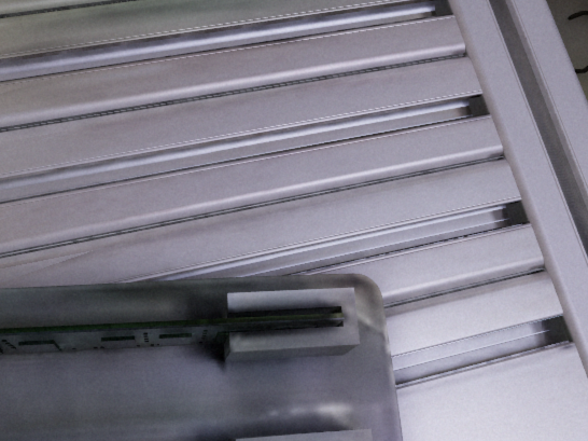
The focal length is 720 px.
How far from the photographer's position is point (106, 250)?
21.5 cm

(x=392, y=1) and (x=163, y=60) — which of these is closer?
(x=163, y=60)

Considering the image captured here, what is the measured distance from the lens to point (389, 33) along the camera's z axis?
0.836 ft

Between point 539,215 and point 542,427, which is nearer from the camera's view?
point 542,427

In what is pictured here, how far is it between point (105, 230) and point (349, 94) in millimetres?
93

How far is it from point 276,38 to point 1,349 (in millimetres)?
142

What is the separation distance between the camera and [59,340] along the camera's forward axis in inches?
7.06

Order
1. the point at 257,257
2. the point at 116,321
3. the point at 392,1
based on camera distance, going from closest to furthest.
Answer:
the point at 116,321
the point at 257,257
the point at 392,1

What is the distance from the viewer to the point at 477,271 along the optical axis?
0.767ft

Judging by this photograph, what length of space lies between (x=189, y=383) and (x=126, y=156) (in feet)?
0.242

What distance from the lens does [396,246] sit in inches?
9.59

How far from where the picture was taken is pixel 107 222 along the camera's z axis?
21.7 cm

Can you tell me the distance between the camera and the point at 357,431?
0.181 metres

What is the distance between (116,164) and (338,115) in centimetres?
7.5

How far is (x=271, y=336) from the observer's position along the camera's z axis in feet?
0.606

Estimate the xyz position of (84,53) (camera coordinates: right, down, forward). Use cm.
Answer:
(-7.2, -5.7, 24.3)

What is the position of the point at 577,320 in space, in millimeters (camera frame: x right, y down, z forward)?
(90, 32, 234)
